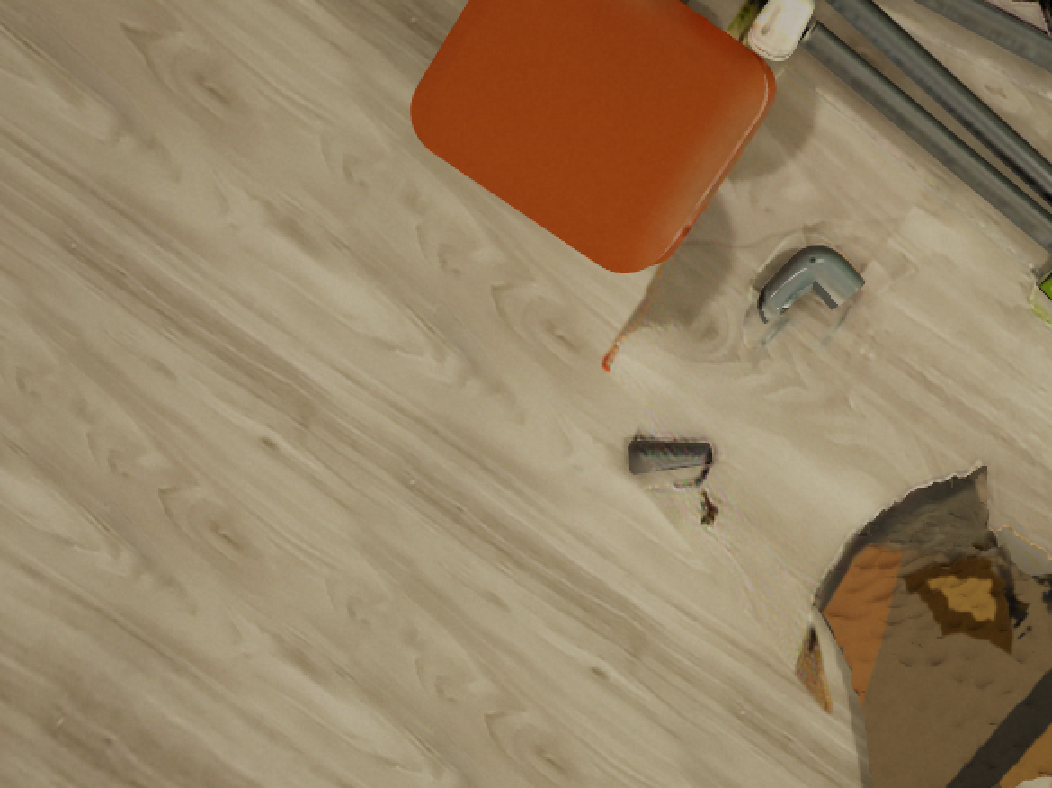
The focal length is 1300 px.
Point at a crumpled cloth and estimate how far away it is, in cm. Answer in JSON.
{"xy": [986, 707], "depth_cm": 128.1}
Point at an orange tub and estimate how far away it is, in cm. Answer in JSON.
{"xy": [588, 150], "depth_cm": 96.1}
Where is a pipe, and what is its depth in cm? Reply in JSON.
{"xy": [927, 125], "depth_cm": 119.7}
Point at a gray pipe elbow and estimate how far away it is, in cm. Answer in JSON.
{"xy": [824, 265], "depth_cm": 122.0}
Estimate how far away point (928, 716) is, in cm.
129.4
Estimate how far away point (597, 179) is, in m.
0.96
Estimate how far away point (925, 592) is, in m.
1.26
